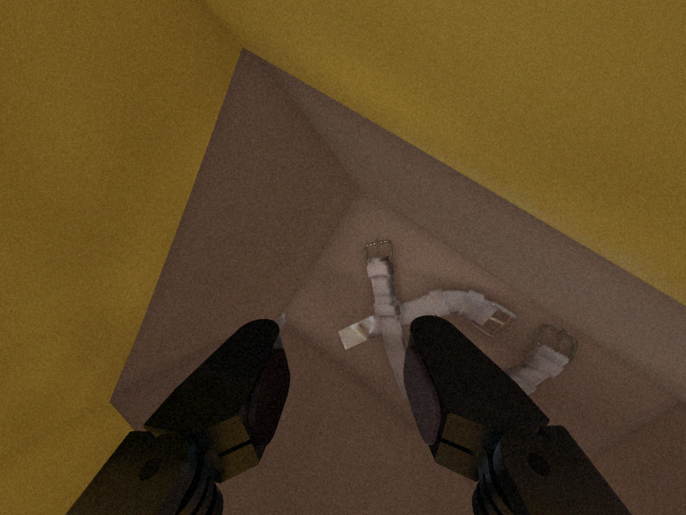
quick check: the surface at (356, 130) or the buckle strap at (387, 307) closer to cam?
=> The surface at (356, 130)
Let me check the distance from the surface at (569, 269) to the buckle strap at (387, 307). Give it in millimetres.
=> 148 mm
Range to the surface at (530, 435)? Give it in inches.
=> 2.5 in
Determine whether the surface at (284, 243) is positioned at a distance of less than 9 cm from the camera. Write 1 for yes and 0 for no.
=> 0
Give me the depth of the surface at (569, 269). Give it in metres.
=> 0.069 m
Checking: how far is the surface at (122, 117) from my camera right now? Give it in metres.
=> 0.053 m
